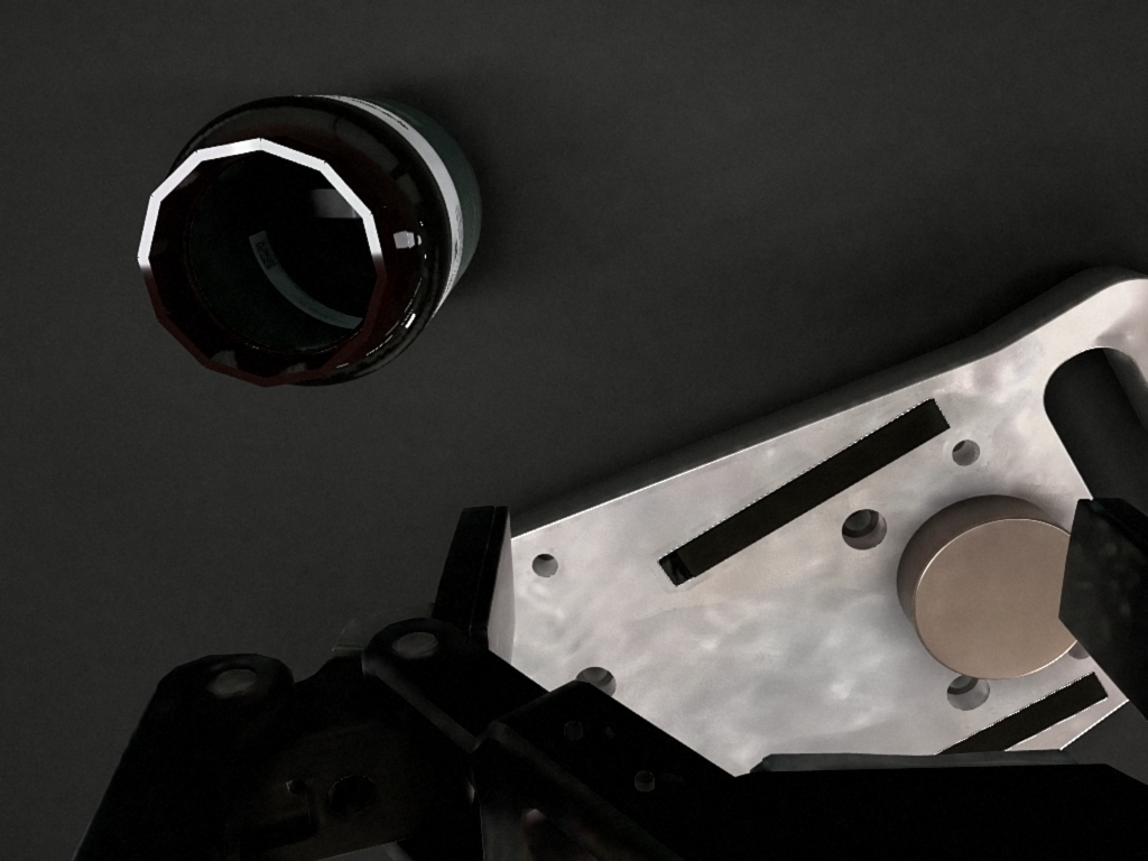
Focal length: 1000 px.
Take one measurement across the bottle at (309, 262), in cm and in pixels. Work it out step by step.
Actual size: about 6.1 cm
Opposite edges: (309, 95), (309, 386)
Size in pixels = 386 - 95 = 291 px
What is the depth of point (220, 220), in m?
0.260
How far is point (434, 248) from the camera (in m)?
0.217
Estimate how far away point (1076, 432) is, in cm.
32.3
